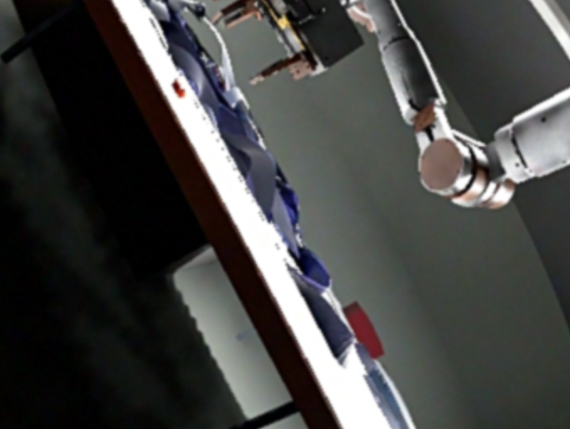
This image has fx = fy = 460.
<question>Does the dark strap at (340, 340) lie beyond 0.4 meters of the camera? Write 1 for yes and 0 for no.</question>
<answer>1</answer>
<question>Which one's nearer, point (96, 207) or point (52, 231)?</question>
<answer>Point (52, 231).</answer>
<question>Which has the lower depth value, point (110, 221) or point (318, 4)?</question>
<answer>Point (318, 4).</answer>
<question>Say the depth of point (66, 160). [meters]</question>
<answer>1.97 meters.</answer>
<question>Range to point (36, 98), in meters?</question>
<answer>1.95 meters.</answer>
